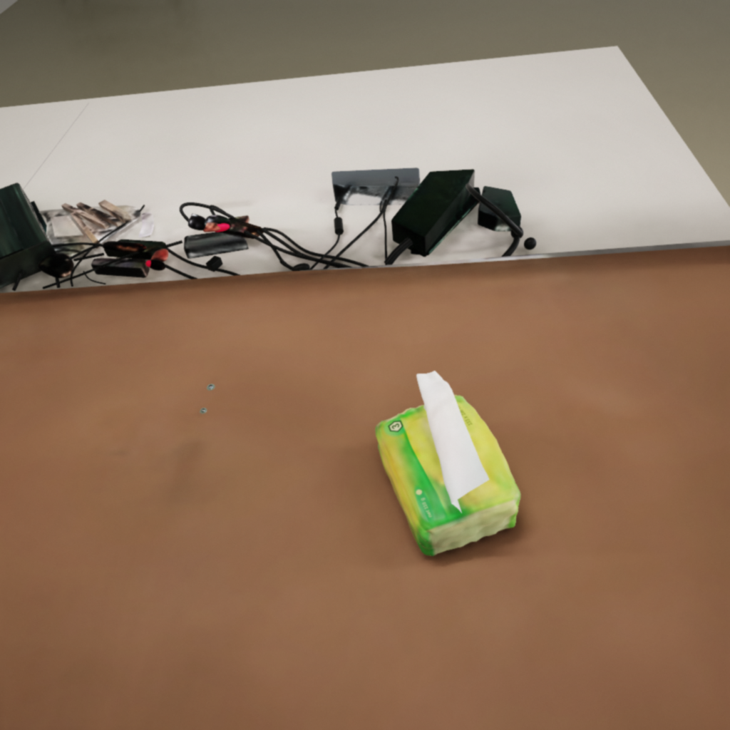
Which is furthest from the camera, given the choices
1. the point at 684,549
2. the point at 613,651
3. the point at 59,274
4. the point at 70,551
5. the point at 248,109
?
the point at 248,109

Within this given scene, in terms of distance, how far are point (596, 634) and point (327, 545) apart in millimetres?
244

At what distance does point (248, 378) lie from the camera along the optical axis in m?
0.71

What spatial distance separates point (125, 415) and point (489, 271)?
50.5cm

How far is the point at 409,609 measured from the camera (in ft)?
1.66

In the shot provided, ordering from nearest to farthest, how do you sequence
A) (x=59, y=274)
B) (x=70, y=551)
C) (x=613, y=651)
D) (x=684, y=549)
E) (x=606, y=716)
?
(x=606, y=716), (x=613, y=651), (x=684, y=549), (x=70, y=551), (x=59, y=274)

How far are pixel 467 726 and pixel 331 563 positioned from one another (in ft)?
0.57

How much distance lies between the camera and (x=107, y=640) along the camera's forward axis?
51.7cm

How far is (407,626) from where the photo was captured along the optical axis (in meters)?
0.50

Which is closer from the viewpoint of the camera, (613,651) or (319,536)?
(613,651)

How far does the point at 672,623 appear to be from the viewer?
1.567 feet

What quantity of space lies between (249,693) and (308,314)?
453 mm

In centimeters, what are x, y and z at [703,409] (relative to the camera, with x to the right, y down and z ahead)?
(35.7, 4.7, 61.3)

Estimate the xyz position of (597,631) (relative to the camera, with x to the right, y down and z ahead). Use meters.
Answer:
(0.192, 0.220, 0.480)

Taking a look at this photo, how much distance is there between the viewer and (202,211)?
3.293 feet

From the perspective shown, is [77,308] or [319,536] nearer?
[319,536]

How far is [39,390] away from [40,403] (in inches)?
0.97

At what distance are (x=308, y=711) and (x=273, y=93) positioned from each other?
1.23 m

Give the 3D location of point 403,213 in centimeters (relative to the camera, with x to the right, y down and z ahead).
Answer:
(5.8, -22.7, 87.1)

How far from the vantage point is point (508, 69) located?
1.26 meters

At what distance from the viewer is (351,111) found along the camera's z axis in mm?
1202

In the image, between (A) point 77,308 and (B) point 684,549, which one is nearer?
(B) point 684,549

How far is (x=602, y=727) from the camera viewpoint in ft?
1.43
